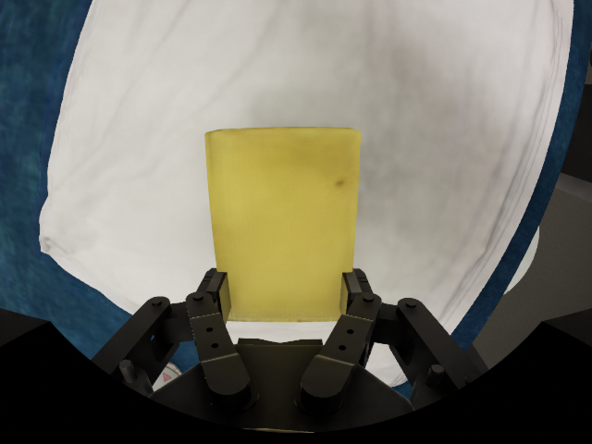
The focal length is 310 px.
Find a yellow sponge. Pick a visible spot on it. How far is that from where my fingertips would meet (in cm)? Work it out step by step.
Where the fingertips would meet: pixel (285, 276), depth ≈ 17.2 cm
Yellow sponge: pixel (293, 232), depth ≈ 14.6 cm
Ahead = object depth - fingertip depth = 14.6 - 17.2 = -2.6 cm
Right of the fingertips ≈ 0.5 cm
Down from the fingertips ≈ -2.6 cm
Total distance = √(ahead² + right² + down²) = √((-2.6)² + 0.5² + (-2.6)²) = 3.7 cm
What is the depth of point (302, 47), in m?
0.18
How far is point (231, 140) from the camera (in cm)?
13.1
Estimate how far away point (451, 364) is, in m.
0.09
